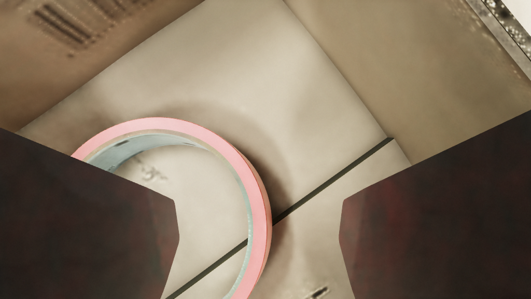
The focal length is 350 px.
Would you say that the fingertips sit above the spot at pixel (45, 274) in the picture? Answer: Yes
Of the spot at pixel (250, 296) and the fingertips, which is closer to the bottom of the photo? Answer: The spot at pixel (250, 296)
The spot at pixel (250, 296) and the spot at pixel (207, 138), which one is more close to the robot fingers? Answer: The spot at pixel (207, 138)
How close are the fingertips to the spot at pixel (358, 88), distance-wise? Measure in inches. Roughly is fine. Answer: 4 inches
